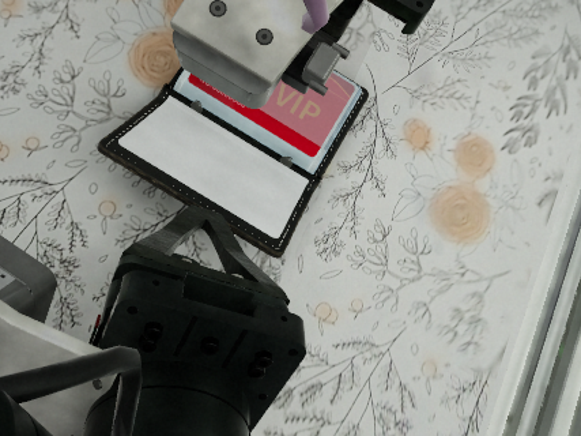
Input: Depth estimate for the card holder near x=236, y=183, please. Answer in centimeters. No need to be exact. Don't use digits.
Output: thirty-three centimetres
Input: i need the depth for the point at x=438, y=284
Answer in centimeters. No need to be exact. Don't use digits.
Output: thirty-seven centimetres
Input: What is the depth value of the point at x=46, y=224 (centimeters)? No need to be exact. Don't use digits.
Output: thirty-four centimetres
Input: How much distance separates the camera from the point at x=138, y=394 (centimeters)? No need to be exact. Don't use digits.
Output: seventeen centimetres
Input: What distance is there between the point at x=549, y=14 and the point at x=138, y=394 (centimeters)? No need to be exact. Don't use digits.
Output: forty centimetres
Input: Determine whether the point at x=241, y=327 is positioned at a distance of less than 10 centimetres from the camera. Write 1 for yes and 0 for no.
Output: 0
